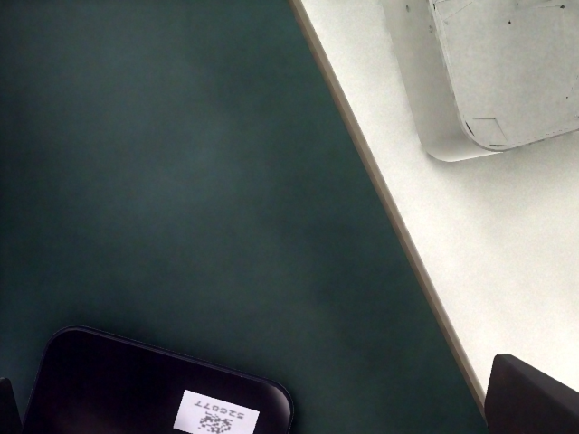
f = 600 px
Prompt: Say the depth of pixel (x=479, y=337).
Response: Around 966 millimeters

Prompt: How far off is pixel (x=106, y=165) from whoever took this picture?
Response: Around 183 millimeters

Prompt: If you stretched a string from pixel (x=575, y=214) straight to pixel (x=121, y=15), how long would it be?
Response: Around 938 millimeters

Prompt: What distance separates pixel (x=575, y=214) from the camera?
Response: Around 966 millimeters

